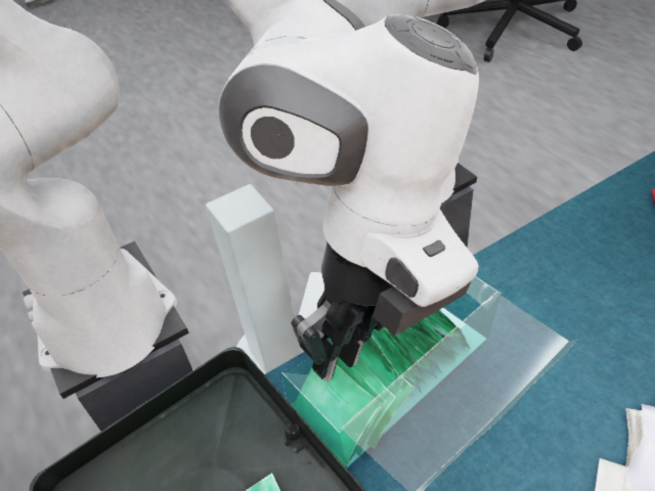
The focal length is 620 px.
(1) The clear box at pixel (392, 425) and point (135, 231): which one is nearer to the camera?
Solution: the clear box at pixel (392, 425)
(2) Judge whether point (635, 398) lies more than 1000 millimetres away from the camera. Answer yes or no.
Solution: no
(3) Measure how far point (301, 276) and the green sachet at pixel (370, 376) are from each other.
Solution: 1191 millimetres
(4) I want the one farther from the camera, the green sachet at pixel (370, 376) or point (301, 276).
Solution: point (301, 276)
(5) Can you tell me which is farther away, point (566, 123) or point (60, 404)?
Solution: point (566, 123)
